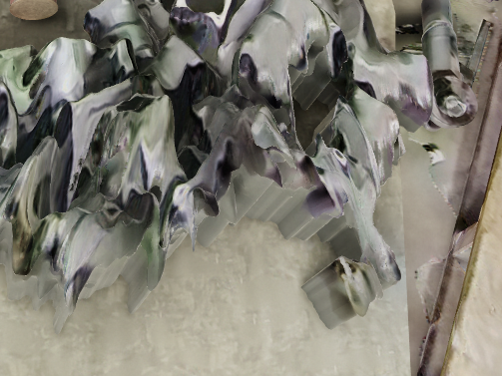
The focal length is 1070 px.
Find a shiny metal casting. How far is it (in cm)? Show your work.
Pixel: (95, 234)
Opposite edges: (52, 262), (201, 221)
Apparent span = sqrt((201 - 52)^2 + (262 - 221)^2) = 155 px
Physical span: about 19.8 cm
Distance = focal length * physical span / apparent span = 1070 * 19.8 / 155 = 136.7 cm
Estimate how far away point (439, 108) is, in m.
1.849
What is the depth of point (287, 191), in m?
1.515
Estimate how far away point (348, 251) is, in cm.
161.3
